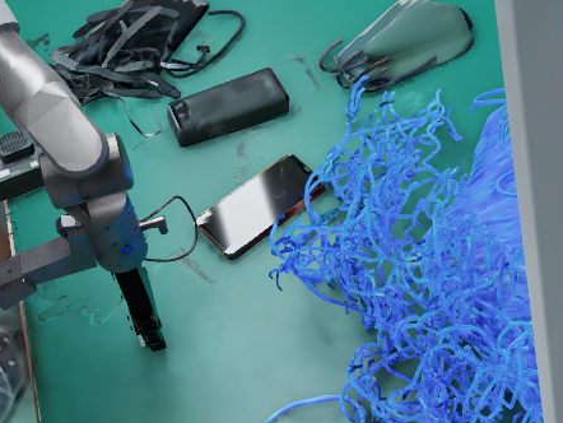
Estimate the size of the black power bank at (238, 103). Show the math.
True size ≈ 15.3 cm
Opposite edges: (170, 126), (283, 89)
Size in the image = √((283 − 170)² + (126 − 89)²) = 119 px
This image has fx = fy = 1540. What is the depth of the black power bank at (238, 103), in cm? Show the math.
Distance from the camera = focal length × true size ÷ size in the image = 1540 × 15.3 ÷ 119 = 198.0 cm
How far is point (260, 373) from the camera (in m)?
1.74
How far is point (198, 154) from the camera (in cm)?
197.3
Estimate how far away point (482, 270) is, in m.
1.60
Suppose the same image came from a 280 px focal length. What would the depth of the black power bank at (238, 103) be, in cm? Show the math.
Distance from the camera = focal length × true size ÷ size in the image = 280 × 15.3 ÷ 119 = 36.0 cm
